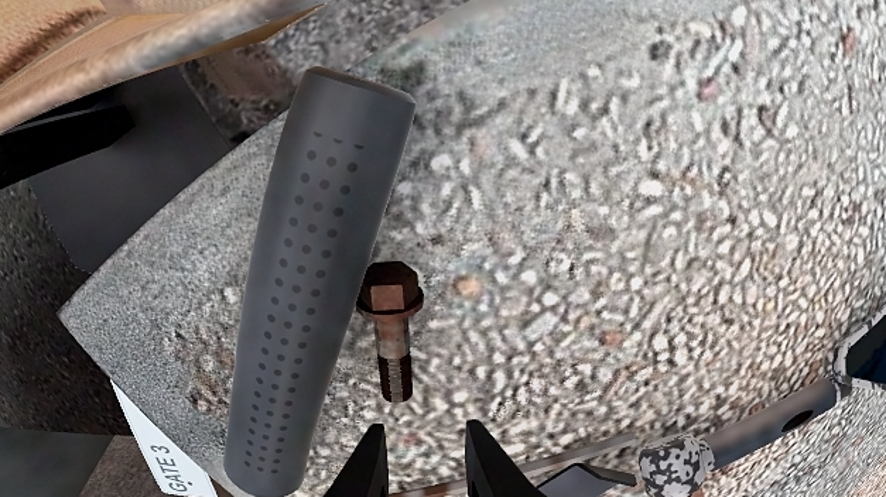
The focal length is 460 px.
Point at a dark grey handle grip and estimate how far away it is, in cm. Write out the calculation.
Location: (287, 322)
Endpoints: (248, 268), (356, 301)
Size in the image = √((356 - 248)² + (301 - 268)²) = 113 px
Actual size ≈ 2.7 cm
Depth = focal length × actual size / size in the image = 460 × 2.7 / 113 = 11.0 cm
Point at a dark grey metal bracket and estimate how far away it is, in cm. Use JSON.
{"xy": [570, 484], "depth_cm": 17.0}
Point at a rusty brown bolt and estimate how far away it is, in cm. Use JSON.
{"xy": [399, 281], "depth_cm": 11.6}
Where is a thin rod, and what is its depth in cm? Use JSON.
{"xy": [532, 468], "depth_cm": 16.4}
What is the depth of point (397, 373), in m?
0.13
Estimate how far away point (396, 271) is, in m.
0.12
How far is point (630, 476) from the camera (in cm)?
16.7
